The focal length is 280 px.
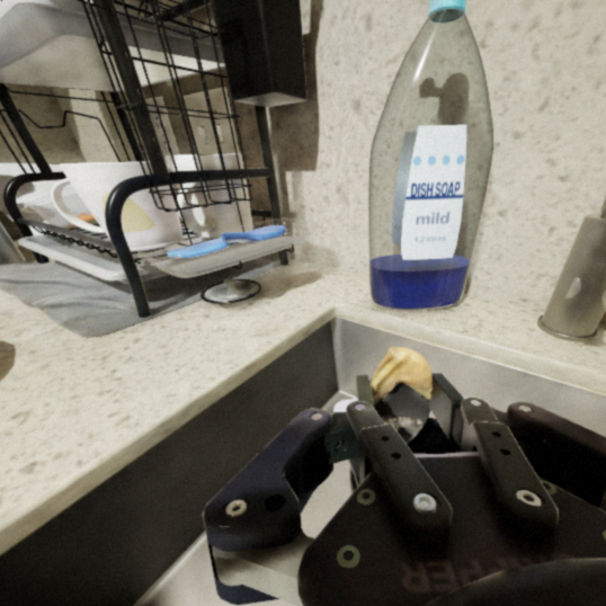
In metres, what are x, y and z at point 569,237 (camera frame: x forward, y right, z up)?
(0.257, 0.288, 0.069)

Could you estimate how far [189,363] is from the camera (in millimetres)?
284

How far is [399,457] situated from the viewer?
0.235ft

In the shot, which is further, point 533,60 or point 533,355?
point 533,60

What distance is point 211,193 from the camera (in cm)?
44.1

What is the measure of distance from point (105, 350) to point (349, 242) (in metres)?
0.34

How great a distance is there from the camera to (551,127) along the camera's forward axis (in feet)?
0.82

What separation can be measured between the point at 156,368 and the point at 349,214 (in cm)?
32.8

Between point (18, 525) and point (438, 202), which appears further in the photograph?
point (438, 202)

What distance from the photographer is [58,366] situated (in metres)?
0.31

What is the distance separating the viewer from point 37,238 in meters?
0.63

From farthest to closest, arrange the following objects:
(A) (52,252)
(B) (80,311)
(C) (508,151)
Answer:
(A) (52,252) > (B) (80,311) > (C) (508,151)

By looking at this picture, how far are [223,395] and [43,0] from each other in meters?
0.35

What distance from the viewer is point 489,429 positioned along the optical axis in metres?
0.08

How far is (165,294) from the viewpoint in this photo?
1.465 feet

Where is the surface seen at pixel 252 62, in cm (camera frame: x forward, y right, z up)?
(37.0, -4.4, 25.8)

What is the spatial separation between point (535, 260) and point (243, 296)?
0.37m

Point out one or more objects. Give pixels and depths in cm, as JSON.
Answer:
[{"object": "black dish rack", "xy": [275, 42], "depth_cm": 35.3}, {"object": "dish soap bottle", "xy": [438, 160], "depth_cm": 26.1}]
